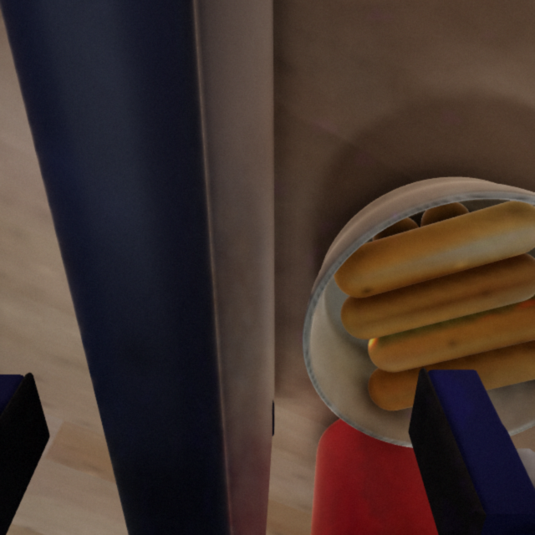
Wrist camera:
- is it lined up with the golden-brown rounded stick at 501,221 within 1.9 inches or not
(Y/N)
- N
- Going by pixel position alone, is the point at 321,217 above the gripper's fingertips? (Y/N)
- Y
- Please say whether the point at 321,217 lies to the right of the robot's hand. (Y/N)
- Y
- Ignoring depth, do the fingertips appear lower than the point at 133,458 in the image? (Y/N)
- N
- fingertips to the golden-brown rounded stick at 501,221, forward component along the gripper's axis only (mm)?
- Approx. 77 millimeters
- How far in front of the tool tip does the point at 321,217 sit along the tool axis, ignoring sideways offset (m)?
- Approx. 0.118 meters
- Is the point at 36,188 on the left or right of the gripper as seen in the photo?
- Left
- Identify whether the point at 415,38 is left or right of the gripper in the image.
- Right
